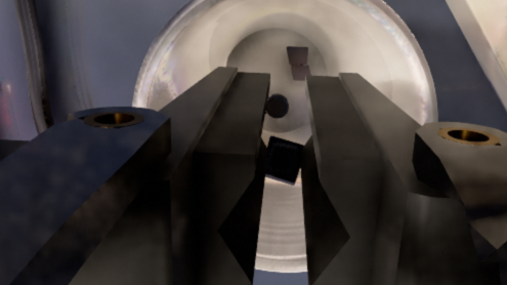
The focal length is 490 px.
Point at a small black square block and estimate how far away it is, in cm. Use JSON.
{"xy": [280, 150], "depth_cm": 11.6}
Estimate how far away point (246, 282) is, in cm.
6.4
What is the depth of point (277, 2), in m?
0.14
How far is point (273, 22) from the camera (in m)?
0.19
